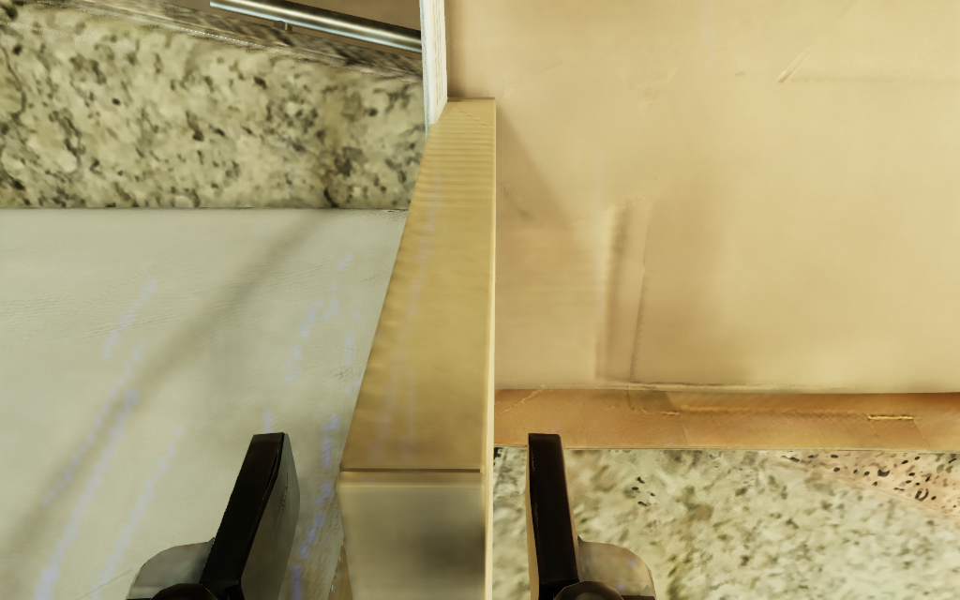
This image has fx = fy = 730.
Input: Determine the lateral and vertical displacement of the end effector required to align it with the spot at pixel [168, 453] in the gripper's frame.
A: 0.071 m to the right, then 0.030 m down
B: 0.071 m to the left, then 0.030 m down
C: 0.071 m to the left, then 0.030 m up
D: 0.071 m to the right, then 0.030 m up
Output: B
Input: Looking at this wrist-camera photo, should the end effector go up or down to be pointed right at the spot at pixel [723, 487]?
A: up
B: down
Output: B
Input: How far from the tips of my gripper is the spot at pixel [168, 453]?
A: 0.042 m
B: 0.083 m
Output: B
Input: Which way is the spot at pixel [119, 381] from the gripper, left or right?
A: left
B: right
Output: A
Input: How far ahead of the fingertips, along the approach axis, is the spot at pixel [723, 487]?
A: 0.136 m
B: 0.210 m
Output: B
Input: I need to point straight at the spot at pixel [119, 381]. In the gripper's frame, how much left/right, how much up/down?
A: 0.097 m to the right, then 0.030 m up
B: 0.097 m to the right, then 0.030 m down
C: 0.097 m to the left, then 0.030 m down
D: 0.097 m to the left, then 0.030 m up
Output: C
